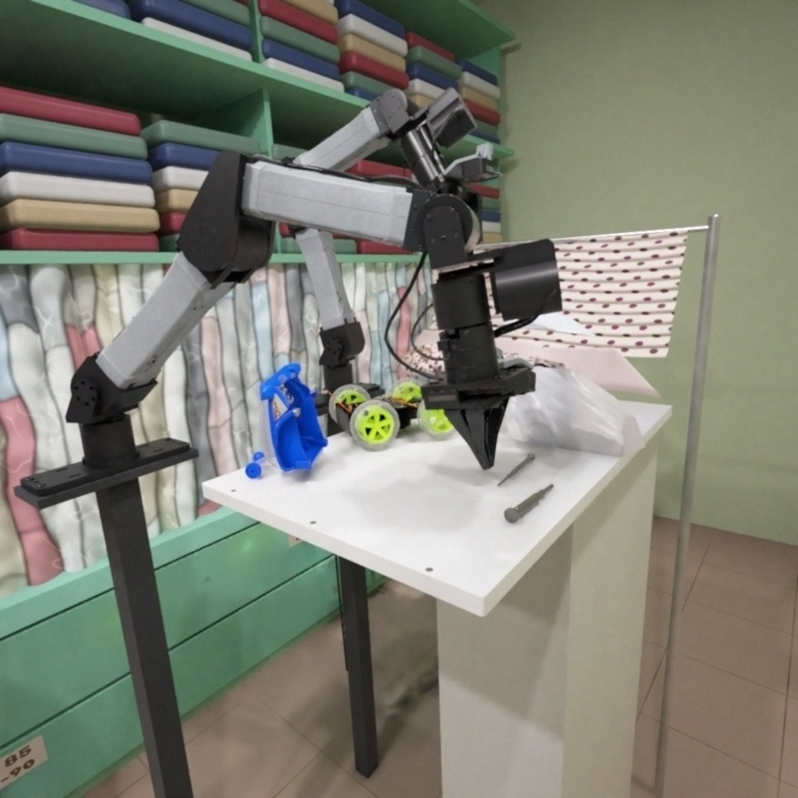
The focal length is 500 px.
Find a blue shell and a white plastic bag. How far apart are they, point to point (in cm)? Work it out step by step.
Blue shell: pixel (298, 428), depth ~ 66.1 cm
White plastic bag: pixel (570, 420), depth ~ 67.0 cm
Offset across the image ~ 36.3 cm
Depth offset = 67.0 - 66.1 = 0.9 cm
Distance = sqrt(offset across the image**2 + depth offset**2) = sqrt(36.3**2 + 0.9**2) = 36.3 cm
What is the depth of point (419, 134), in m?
0.840
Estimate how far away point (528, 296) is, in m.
0.475
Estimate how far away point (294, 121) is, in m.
1.780
